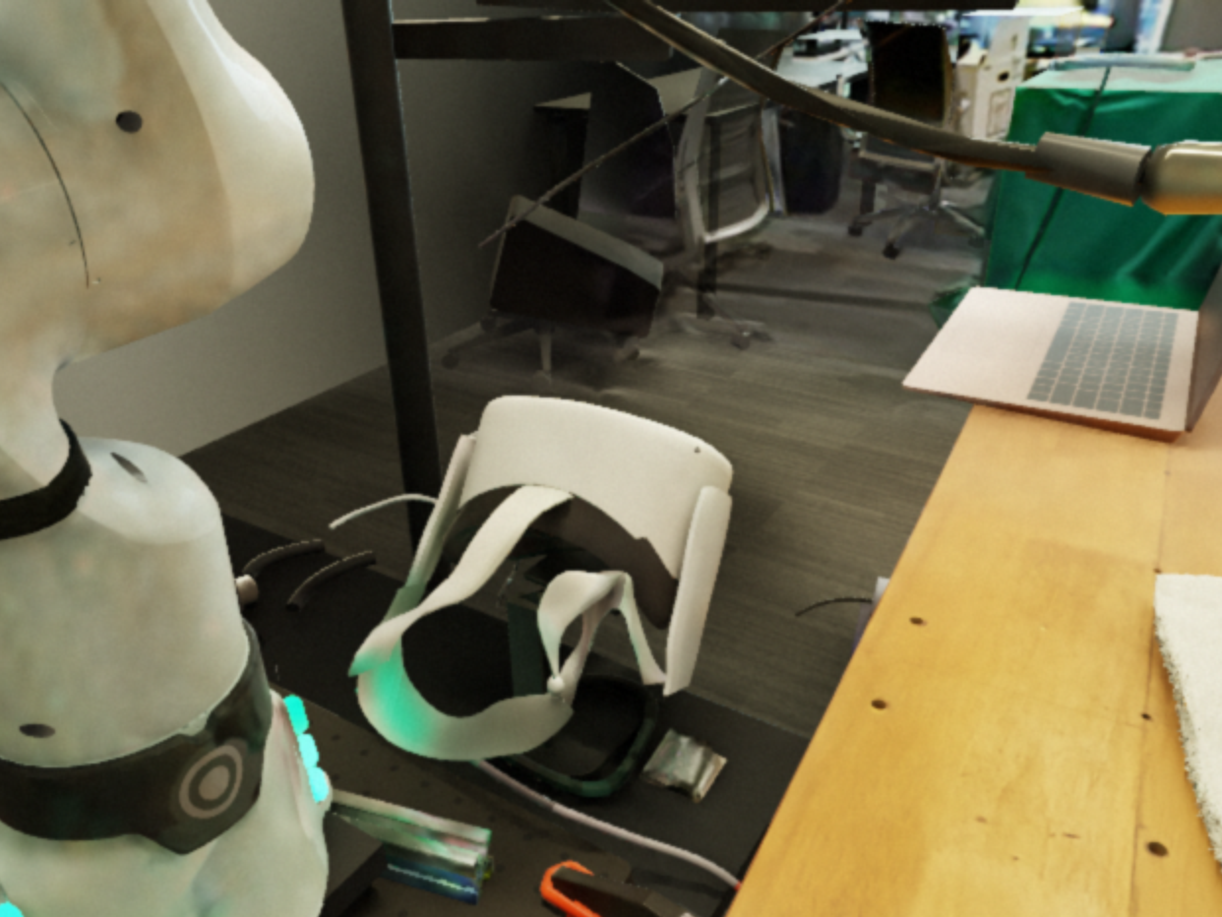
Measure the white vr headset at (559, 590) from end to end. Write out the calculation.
Real size ~ 20.5 cm
Edge pixels: (478, 759), (642, 419)
Apparent size = sqrt((642 - 478)**2 + (759 - 419)**2) = 377 px
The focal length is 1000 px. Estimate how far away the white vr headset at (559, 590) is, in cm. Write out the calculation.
Distance from the camera = focal length * real size / apparent size = 1000 * 20.5 / 377 = 54.4 cm
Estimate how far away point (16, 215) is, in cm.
29.0
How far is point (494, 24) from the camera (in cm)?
67.7
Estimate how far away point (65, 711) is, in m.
0.363
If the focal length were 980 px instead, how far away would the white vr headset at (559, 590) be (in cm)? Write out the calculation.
Distance from the camera = focal length * real size / apparent size = 980 * 20.5 / 377 = 53.3 cm
